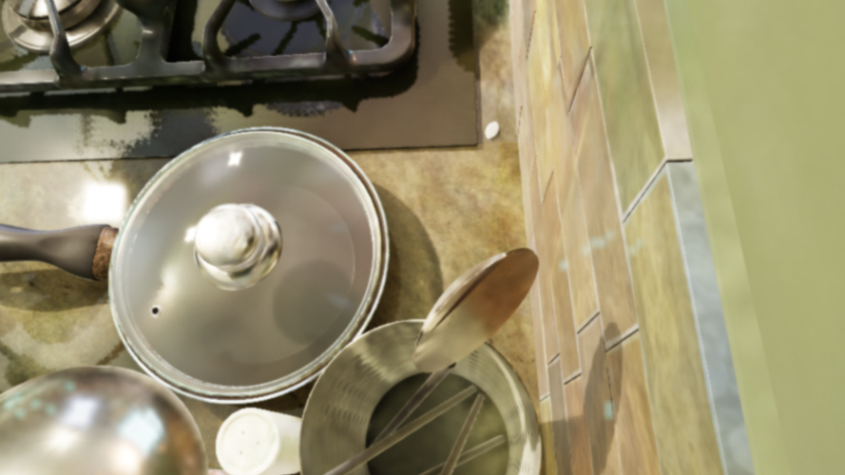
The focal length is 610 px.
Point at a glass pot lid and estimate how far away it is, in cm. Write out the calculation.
Position in the image: (237, 310)
Edges: (146, 363), (345, 164)
Size in the image = √((345 − 146)² + (363 − 164)²) = 281 px
True size ≈ 19.0 cm
Depth = focal length × true size / size in the image = 610 × 19.0 / 281 = 41.2 cm
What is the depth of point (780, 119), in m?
0.129
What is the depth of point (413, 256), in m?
0.461
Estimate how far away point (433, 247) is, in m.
0.462
